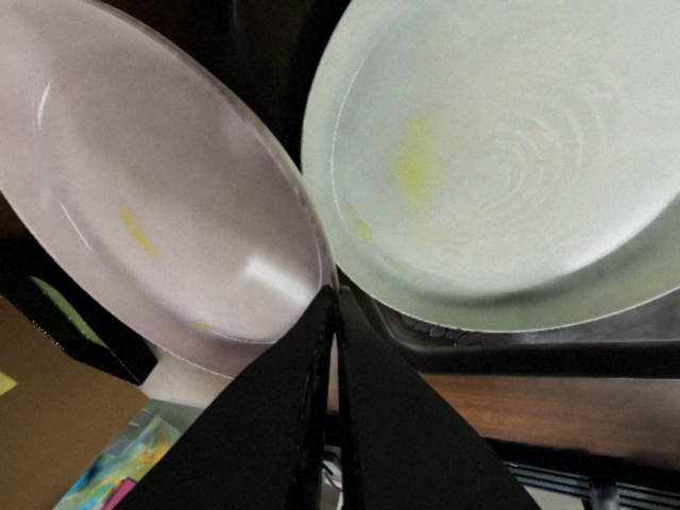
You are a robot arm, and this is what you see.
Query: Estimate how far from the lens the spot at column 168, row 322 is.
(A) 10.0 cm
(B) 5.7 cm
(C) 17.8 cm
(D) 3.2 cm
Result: C
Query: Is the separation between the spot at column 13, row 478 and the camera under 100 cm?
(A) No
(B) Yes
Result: B
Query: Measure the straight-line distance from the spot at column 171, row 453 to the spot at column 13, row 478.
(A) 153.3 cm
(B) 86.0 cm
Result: B
